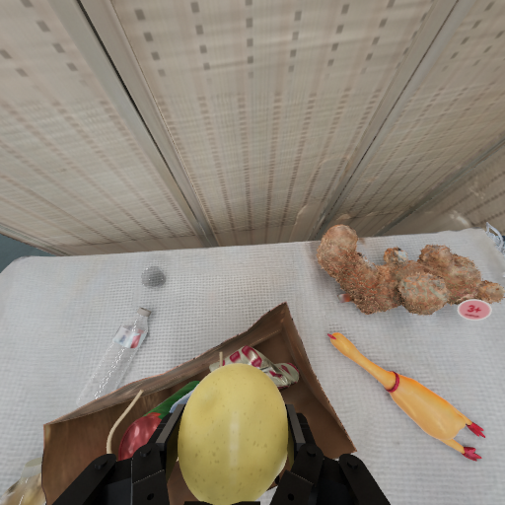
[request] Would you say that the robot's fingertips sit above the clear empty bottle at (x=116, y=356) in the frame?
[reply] No.
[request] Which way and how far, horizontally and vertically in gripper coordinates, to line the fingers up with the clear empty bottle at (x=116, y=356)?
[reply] The gripper should go 0.274m to the left and 0.062m down.
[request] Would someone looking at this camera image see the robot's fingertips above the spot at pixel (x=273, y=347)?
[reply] No.
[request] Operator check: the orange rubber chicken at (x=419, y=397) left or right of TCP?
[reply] Going by the photo, right.
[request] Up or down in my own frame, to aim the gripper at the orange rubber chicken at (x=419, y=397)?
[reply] To aim directly at the orange rubber chicken at (x=419, y=397), the end effector must shift, in its own frame, down.
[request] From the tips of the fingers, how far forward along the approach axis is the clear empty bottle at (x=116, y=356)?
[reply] Approximately 0.281m.
